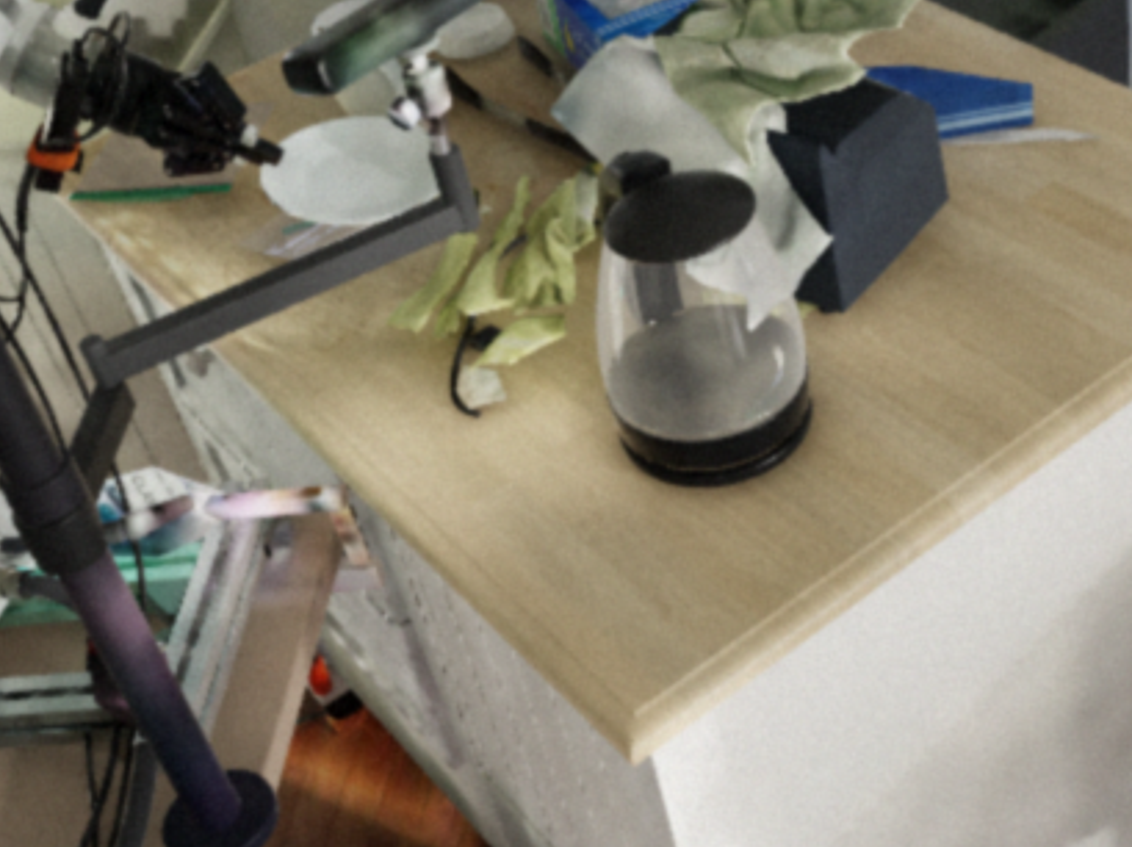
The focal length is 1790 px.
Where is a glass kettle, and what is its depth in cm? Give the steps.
Location: (720, 386)
Opposite edges: (676, 172), (719, 470)
Size in the image = √((719 - 676)² + (470 - 172)²) = 301 px
Actual size ≈ 22.1 cm
Depth = focal length × actual size / size in the image = 1790 × 22.1 / 301 = 131.4 cm
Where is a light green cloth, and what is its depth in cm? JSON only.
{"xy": [560, 228], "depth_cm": 148.9}
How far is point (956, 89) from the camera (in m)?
1.621
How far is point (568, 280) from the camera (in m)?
1.446
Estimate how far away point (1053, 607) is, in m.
1.529
